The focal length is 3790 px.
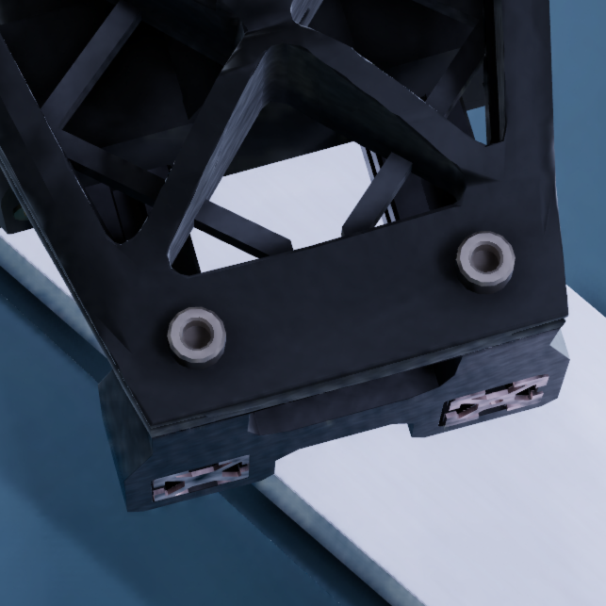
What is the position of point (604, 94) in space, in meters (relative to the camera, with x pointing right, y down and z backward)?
(0.041, -0.028, -0.516)

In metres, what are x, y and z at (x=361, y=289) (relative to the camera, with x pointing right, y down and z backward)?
(0.005, -0.001, -0.348)

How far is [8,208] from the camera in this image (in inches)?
14.72

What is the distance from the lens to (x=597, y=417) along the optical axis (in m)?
0.488

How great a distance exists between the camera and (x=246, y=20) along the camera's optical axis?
346 millimetres

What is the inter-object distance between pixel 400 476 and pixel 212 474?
11.6 cm

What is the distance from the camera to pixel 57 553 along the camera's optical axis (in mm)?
496

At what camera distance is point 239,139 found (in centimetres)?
35.4

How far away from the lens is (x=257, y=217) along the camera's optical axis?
0.493 m

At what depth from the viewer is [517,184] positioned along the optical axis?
350 millimetres

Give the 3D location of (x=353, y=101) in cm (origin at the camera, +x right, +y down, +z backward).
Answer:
(0.5, -1.8, -34.7)

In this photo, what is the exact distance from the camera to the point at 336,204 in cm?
49.4

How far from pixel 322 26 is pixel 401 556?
129 mm

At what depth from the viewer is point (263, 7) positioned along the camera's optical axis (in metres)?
0.346
